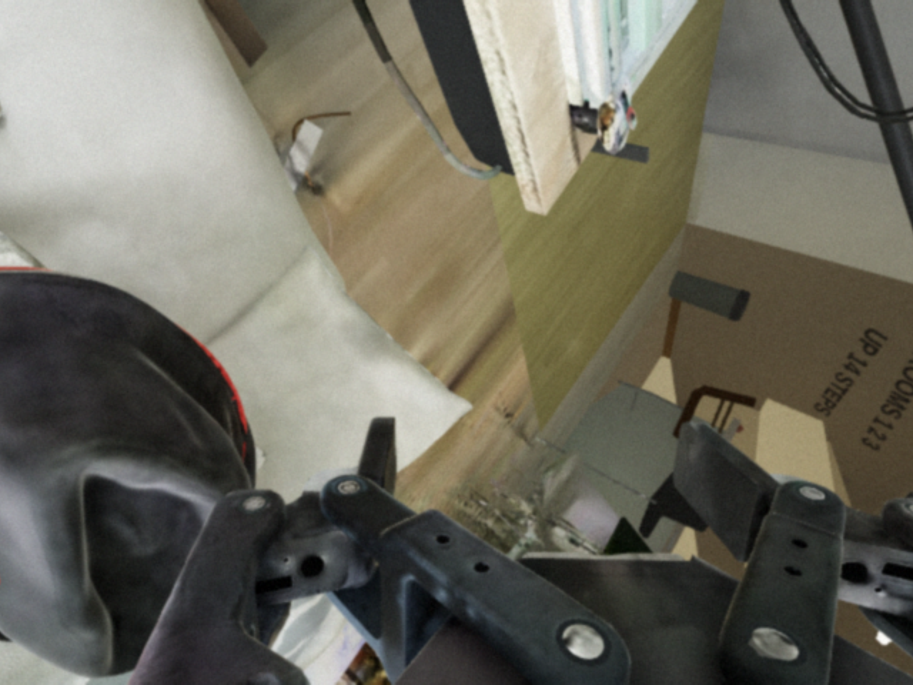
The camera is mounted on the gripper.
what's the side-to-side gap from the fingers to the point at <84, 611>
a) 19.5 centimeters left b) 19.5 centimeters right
a

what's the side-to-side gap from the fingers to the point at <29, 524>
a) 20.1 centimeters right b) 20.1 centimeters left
b

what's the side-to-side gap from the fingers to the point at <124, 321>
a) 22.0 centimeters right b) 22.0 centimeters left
b

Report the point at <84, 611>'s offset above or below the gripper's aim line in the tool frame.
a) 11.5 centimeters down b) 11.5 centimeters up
a

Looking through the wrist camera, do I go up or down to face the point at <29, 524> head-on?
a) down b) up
a

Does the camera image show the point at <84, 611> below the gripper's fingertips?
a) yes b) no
a

